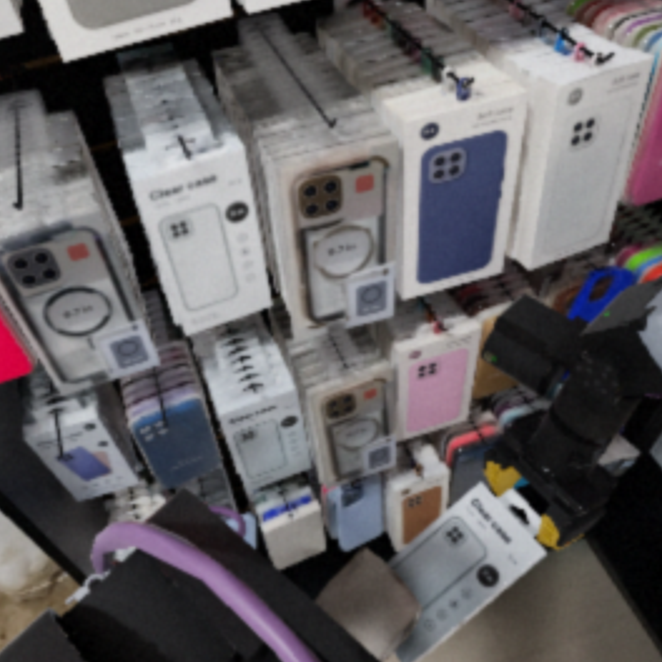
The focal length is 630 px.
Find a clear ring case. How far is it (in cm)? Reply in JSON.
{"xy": [314, 189], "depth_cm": 48.9}
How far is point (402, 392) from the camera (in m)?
0.761
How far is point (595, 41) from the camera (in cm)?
53.3
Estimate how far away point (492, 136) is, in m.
0.505
